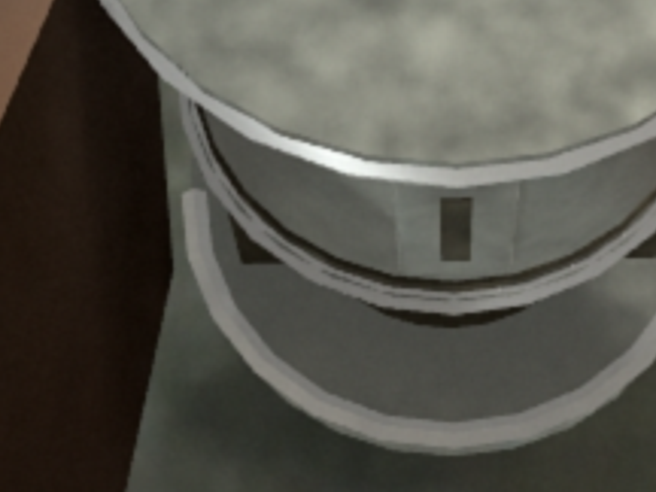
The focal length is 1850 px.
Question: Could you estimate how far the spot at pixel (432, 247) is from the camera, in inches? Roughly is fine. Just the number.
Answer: 3

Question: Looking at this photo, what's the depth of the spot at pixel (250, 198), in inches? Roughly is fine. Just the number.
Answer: 3

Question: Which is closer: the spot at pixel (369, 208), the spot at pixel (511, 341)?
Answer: spot at pixel (369, 208)

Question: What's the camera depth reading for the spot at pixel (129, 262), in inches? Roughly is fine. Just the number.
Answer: 3

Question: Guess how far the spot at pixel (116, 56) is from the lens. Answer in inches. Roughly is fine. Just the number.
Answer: 3

